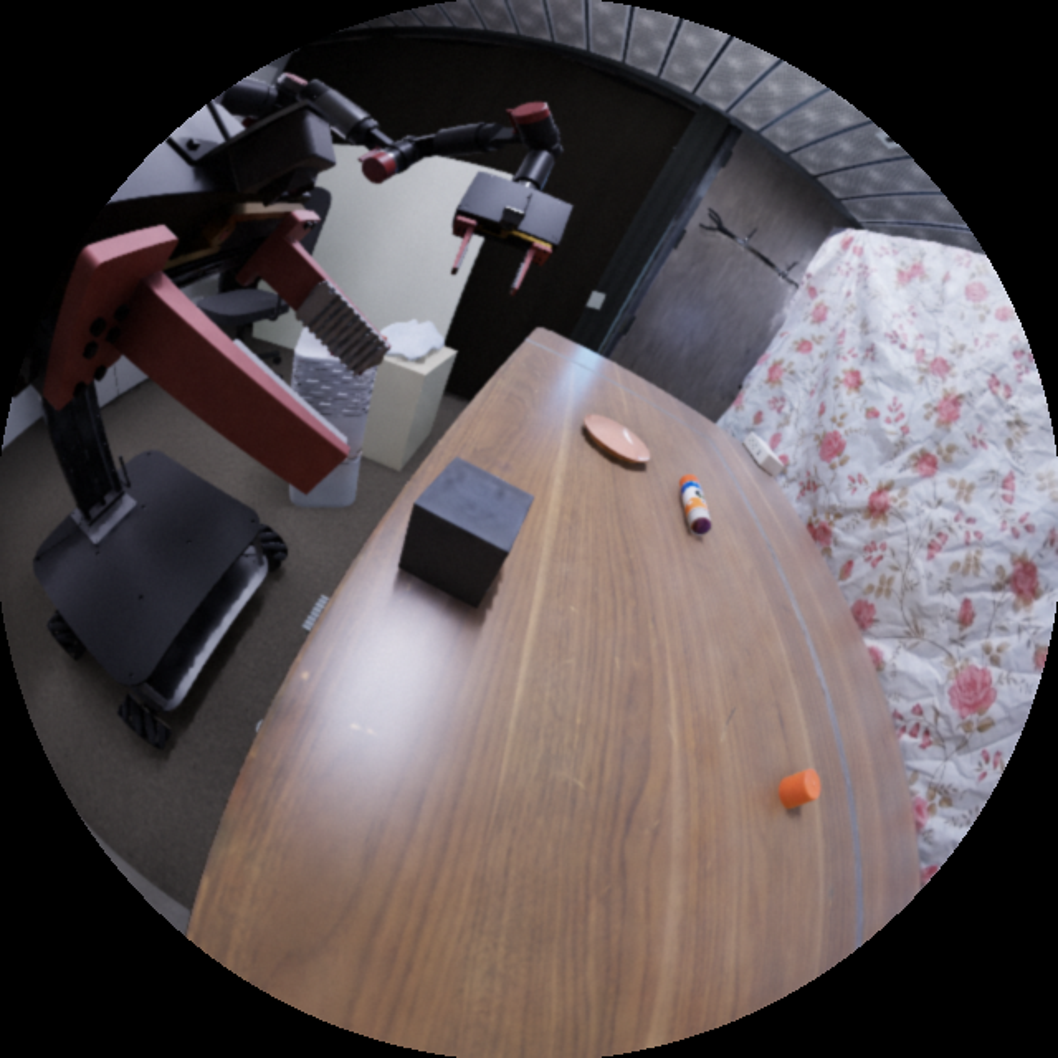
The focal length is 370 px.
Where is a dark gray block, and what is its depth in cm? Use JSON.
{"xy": [452, 552], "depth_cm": 18.3}
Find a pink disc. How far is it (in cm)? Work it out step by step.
Position in the image: (632, 445)
Endpoints: (584, 418), (647, 460)
Span in pixels = √((647 − 584)² + (460 − 418)²) = 76 px
Actual span ≈ 9.8 cm
Distance from the camera = focal length × actual span ÷ span in pixels = 370 × 9.8 ÷ 76 = 47.7 cm
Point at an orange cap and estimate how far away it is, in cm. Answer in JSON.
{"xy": [805, 792], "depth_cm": 16.1}
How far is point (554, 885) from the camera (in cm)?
11.0
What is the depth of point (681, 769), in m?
0.18
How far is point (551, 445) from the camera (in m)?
0.38
